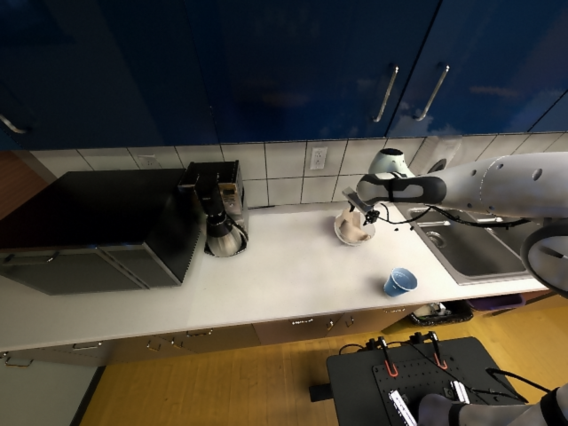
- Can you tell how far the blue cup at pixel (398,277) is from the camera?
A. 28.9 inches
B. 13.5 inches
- A. 28.9 inches
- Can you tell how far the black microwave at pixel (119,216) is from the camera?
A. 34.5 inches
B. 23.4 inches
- B. 23.4 inches
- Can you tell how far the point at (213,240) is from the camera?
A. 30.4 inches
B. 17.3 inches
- A. 30.4 inches
